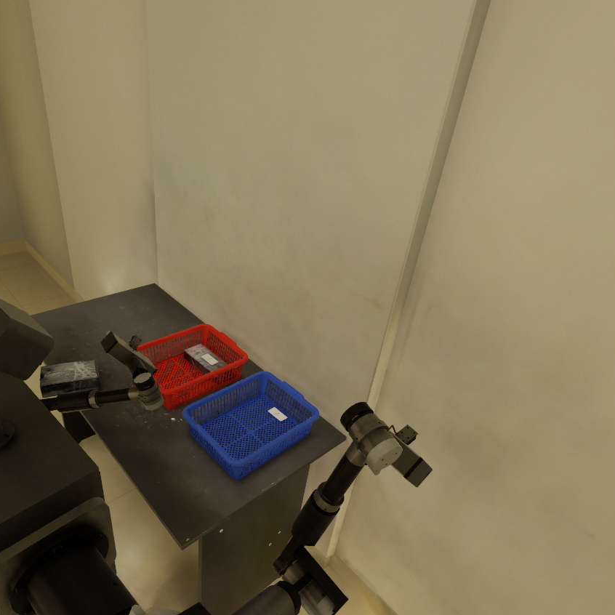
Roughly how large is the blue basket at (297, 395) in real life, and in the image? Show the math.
Actual size ≈ 33.8 cm
Edge pixels: (204, 448), (296, 389)
Apparent size = √((296 − 204)² + (448 − 389)²) = 109 px
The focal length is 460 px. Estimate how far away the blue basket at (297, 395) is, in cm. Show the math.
Depth = focal length × actual size ÷ apparent size = 460 × 33.8 ÷ 109 = 142.6 cm
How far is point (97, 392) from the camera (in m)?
1.246
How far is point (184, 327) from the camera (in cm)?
188.8
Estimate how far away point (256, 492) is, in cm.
126.5
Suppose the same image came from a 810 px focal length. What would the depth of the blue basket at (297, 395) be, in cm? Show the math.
Depth = focal length × actual size ÷ apparent size = 810 × 33.8 ÷ 109 = 251.2 cm
